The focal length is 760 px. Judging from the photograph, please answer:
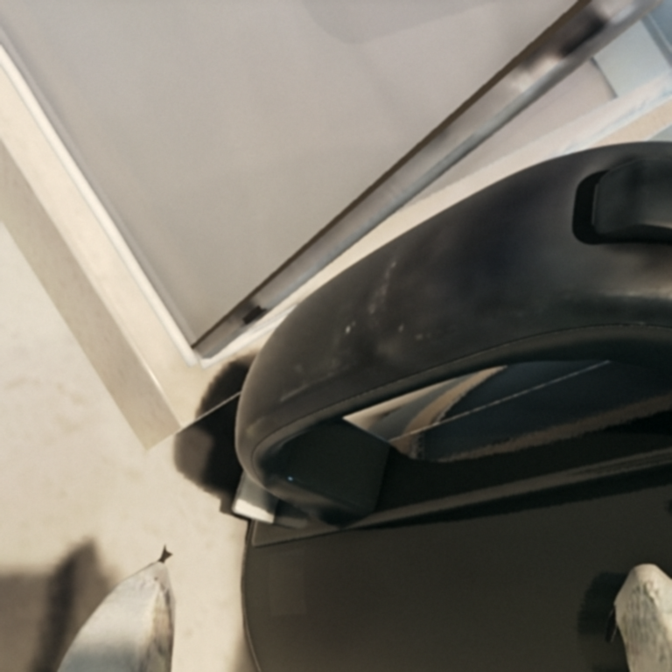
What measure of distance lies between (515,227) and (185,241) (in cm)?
13.7

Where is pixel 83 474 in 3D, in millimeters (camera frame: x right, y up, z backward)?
(-87, -48, -264)

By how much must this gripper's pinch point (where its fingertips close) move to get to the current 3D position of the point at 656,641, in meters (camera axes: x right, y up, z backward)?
(0.033, -0.004, 0.011)

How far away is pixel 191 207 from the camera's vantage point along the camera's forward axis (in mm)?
218

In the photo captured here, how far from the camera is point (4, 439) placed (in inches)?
10.02

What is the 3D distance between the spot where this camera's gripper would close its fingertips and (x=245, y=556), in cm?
18.4

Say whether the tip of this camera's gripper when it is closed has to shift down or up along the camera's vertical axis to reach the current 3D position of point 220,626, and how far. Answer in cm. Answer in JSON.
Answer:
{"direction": "down", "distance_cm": 6.9}

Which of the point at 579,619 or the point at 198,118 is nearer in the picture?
the point at 579,619

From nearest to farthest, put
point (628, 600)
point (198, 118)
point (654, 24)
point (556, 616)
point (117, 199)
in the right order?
point (628, 600)
point (654, 24)
point (556, 616)
point (198, 118)
point (117, 199)

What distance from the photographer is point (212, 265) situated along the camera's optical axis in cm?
22.3

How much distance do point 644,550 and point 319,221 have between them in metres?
0.099

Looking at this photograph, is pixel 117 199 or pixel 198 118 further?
pixel 117 199

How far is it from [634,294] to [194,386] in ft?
0.580

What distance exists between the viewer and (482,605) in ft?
0.567

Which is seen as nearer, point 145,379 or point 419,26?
point 419,26

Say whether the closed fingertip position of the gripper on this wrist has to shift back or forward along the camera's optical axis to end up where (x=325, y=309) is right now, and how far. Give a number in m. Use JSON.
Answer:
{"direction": "forward", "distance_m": 0.045}

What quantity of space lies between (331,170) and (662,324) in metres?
0.090

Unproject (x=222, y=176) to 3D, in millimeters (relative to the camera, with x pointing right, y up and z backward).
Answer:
(-30, 42, -201)

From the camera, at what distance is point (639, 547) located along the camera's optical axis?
0.139m

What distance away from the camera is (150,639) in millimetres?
92

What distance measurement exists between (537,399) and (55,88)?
17.8cm

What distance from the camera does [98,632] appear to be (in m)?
0.093

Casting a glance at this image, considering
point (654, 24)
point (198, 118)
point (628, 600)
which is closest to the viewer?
point (628, 600)

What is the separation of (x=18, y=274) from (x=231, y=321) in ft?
0.315

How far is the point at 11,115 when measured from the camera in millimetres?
250

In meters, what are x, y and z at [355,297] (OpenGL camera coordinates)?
(0.004, 0.007, -0.141)

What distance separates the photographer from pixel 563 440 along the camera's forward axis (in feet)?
0.519
